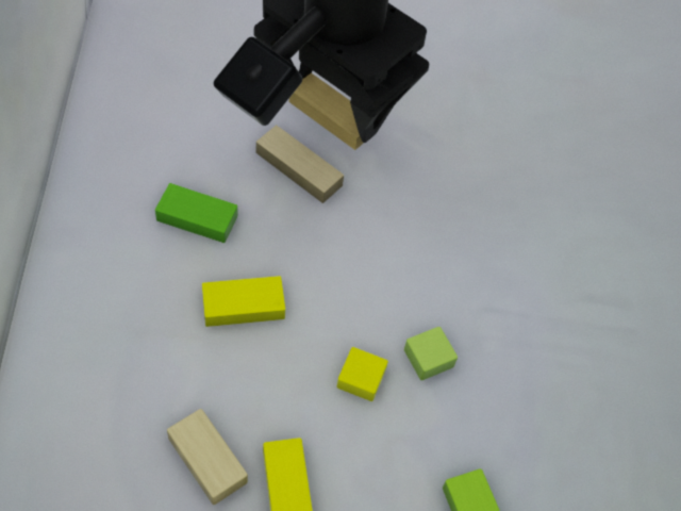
40 centimeters — is the spot at x=327, y=177 closer than that to the camera? Return JSON. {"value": false}
How far away from the viewer does the small yellow block located at x=367, y=376 sit (centimetres)? Return JSON. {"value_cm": 68.3}
How far does the long yellow block located at x=279, y=462 sit from the spot at x=327, y=177 (centimetres)? Return JSON. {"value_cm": 23.7}
Which is the closer of the two, the spot at x=466, y=185 or the plain wooden block located at x=217, y=456? Return JSON. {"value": "plain wooden block located at x=217, y=456"}
What's the straight distance from the spot at x=195, y=281 over to the plain wooden block located at x=217, y=456 (centimetres)? Return JSON. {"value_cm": 14.4}
